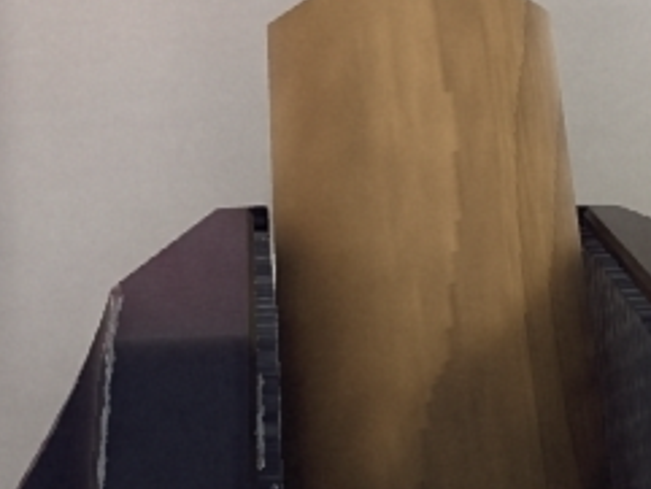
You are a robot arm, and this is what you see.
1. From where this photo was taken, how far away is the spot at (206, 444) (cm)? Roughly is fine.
7 cm
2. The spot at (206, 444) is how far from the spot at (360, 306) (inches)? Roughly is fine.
1 in
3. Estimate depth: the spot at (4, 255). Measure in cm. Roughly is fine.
17 cm
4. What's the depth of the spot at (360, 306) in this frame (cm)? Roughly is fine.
9 cm
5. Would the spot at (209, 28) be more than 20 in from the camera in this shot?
No
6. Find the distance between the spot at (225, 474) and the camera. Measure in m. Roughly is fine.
0.07 m
